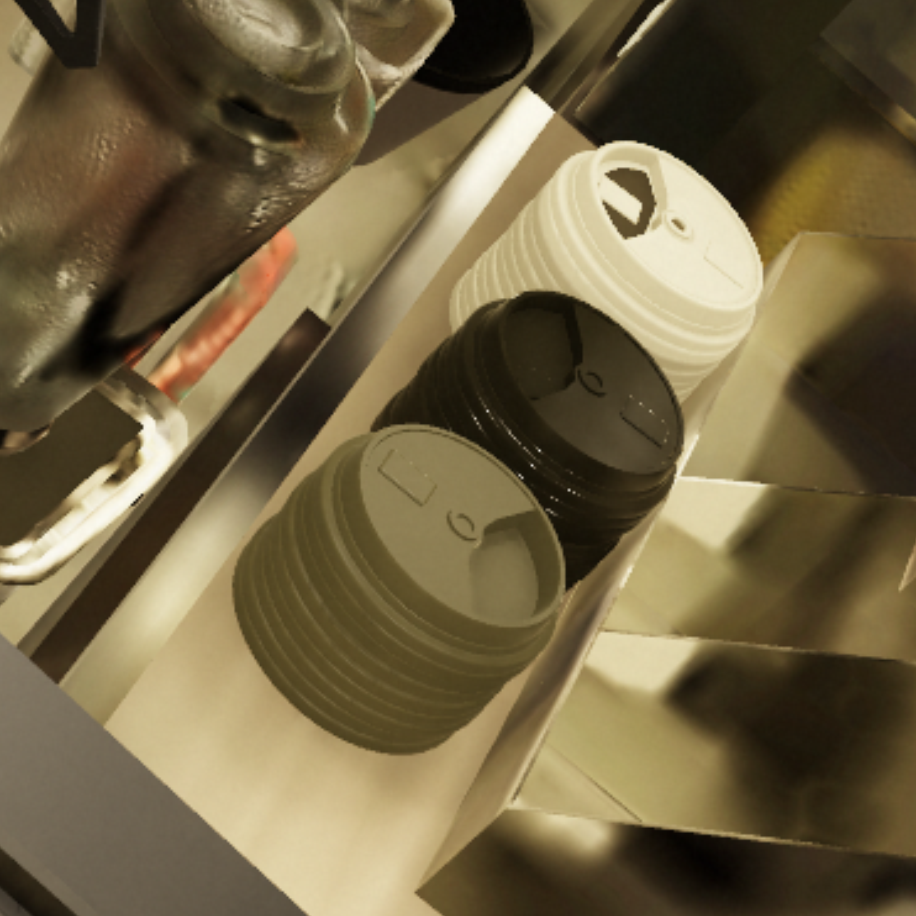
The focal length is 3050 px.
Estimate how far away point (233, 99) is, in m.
1.694
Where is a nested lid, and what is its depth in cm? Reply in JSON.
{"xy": [425, 485], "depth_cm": 97.6}
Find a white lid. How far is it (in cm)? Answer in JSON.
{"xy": [709, 270], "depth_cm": 112.9}
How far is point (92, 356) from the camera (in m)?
1.833
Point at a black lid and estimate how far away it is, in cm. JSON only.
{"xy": [578, 458], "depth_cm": 103.0}
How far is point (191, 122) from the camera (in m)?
1.680
